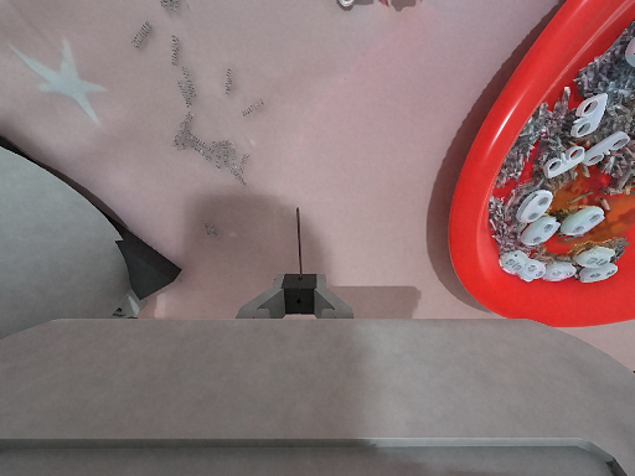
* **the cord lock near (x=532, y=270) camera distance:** 170 millimetres.
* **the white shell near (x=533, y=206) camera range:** 132 millimetres.
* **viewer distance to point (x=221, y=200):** 148 millimetres.
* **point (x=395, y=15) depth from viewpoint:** 95 millimetres.
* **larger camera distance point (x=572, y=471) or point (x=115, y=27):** Point (x=115, y=27).
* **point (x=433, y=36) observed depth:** 99 millimetres.
